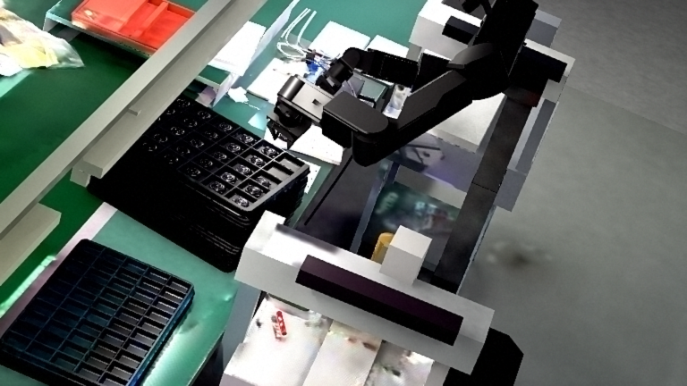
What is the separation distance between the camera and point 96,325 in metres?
3.657

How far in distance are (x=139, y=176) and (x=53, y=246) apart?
293mm

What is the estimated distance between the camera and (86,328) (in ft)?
11.994

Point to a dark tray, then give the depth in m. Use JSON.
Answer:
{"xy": [114, 325], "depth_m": 3.692}

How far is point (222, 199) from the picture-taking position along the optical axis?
3961 mm

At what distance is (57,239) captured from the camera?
3.959 meters

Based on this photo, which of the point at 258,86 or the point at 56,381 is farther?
the point at 258,86

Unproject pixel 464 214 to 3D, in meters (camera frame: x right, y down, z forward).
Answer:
(0.331, 0.060, 4.304)

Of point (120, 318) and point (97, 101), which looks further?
point (97, 101)

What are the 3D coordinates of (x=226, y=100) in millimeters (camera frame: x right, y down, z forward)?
(-350, -278, 4735)

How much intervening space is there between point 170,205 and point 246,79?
2.984ft

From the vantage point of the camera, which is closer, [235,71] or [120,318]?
[120,318]

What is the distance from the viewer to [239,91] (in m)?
4.779

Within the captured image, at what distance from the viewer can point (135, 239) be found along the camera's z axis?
4.049 metres

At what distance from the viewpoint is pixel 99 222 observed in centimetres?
406.7

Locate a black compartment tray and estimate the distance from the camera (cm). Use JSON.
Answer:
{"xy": [283, 172], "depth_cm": 416.6}

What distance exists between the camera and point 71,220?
4.041m

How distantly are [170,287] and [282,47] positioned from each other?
1455mm

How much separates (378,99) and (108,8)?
90.5cm
